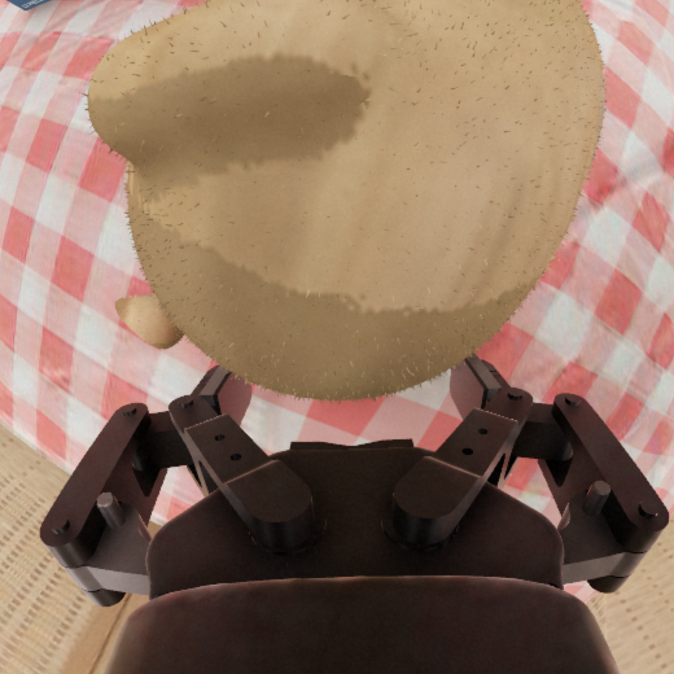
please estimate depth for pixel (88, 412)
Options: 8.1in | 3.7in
8.1in
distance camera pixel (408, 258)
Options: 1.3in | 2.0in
2.0in
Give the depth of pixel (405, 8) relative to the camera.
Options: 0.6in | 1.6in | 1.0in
1.6in
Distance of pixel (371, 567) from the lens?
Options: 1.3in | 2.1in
2.1in
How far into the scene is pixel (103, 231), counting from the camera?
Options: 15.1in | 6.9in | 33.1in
6.9in
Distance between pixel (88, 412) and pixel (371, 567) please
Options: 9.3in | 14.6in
9.3in
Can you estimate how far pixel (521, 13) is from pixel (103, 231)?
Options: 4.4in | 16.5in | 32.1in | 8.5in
8.5in
